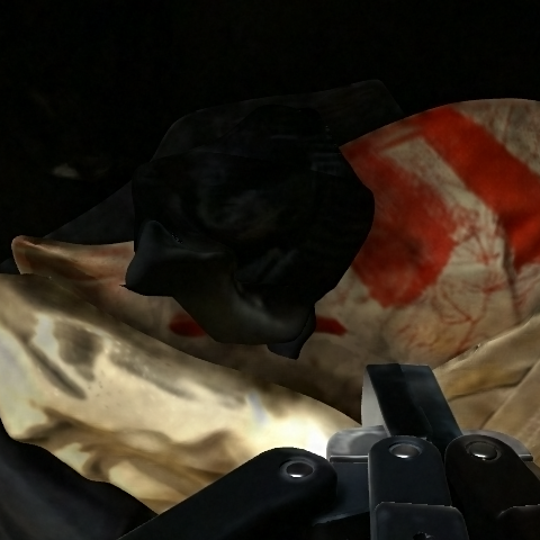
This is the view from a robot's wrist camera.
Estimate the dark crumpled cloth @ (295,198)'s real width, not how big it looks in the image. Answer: ~7.6 cm
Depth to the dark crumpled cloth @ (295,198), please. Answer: ~24.6 cm
